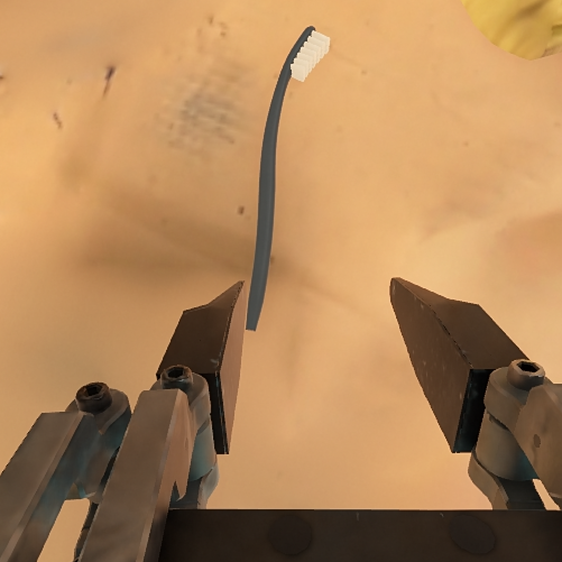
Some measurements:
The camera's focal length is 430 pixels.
Give me the range from the camera to the toothbrush at x=314, y=44. Give it in centimetres. Round it. Digits only.
26

Length of the straight line joining the point at x=206, y=365 and the toothbrush at x=314, y=44 (centimetres)? Round it. Digits only.
23

Distance of the point at x=236, y=338 from the lens (centimetres)? Round it. Digits only.
11

